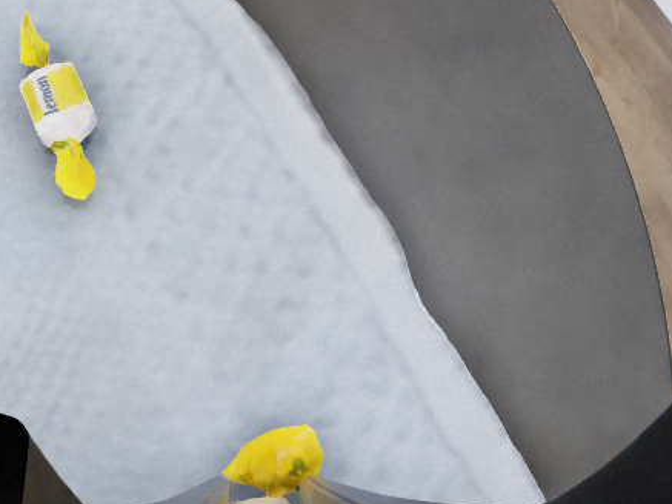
What's the depth of the sweet at (277, 474) in this frame?
about 10.7 centimetres
Compute the depth of the point at (480, 298) in camera coordinates.
about 15.1 centimetres
Depth ordering question: the point at (471, 88) in front of the point at (154, 182) relative to the camera?
no
Distance of the point at (212, 76) from the lens?
about 15.2 centimetres
What is the depth value of the point at (172, 318)?
about 13.3 centimetres
Tell me how far it is between the sweet at (277, 474) and the point at (480, 298).
about 7.2 centimetres
